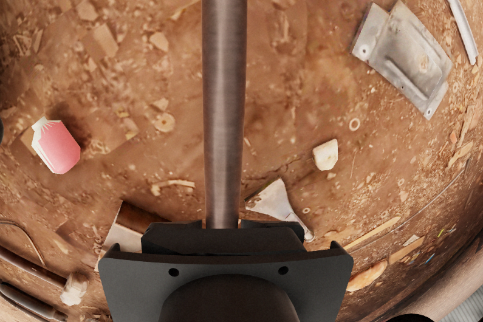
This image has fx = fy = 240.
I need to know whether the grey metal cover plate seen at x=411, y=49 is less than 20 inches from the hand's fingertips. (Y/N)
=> Y
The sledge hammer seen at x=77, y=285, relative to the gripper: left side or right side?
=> left
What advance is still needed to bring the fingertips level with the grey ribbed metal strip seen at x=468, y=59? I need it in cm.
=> 4.6 centimeters
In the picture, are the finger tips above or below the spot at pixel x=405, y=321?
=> above
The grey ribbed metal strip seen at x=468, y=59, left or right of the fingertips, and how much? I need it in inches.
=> 15.3 inches to the right
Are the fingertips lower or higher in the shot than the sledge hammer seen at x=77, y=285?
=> higher
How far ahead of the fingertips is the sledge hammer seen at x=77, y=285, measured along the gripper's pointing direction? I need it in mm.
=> 122 millimeters
